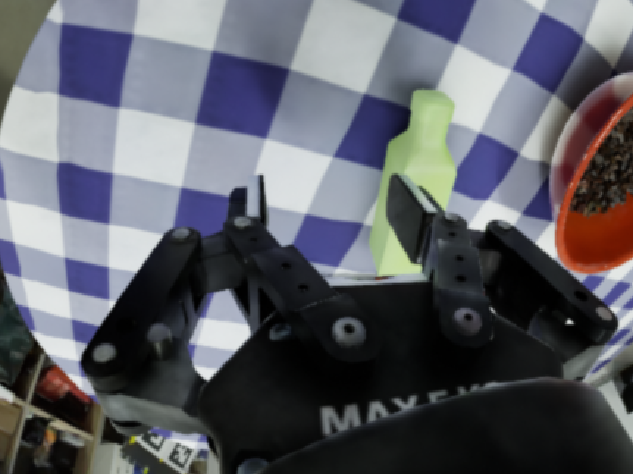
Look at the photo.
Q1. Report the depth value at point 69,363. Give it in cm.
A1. approx. 36.1 centimeters

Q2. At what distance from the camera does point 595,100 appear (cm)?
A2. approx. 18.5 centimeters

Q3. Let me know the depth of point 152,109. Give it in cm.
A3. approx. 19.0 centimeters

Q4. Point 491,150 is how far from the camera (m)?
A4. approx. 0.235 meters

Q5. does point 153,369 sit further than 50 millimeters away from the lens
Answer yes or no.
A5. yes

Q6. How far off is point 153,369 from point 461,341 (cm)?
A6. approx. 6.5 centimeters

